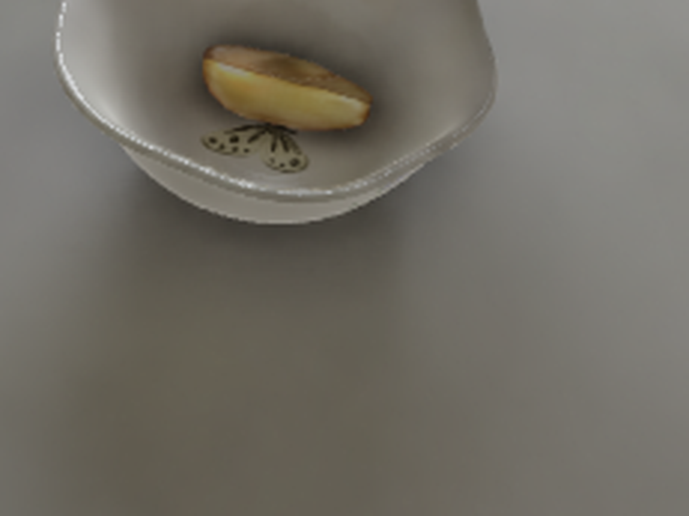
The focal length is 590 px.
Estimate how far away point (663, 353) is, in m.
0.202
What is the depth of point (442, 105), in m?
0.190
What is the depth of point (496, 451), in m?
0.175
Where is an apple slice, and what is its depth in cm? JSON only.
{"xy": [263, 82], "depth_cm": 19.6}
